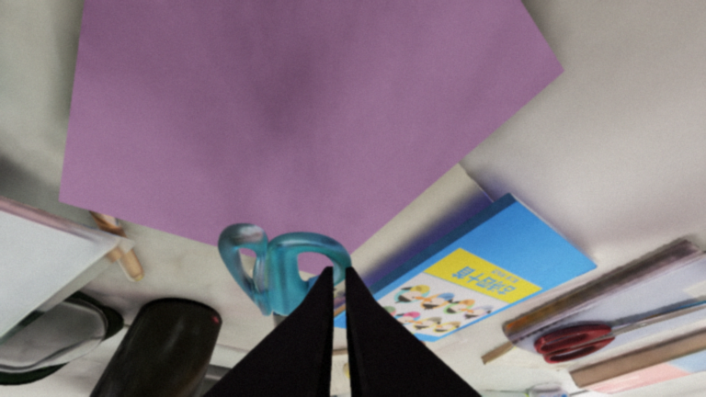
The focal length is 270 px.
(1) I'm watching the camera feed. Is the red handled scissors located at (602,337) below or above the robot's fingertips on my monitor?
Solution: Below.
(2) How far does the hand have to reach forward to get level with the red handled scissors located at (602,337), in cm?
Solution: Around 10.7 centimetres.
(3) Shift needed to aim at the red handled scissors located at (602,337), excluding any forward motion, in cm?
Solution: Right: 30.0 centimetres and down: 19.8 centimetres.
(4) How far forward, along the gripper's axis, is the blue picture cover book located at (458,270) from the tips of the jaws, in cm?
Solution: Around 8.3 centimetres.
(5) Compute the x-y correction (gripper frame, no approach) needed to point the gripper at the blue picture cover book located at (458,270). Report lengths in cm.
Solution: Right: 9.8 centimetres and down: 7.1 centimetres.
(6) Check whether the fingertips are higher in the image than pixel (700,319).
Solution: Yes.
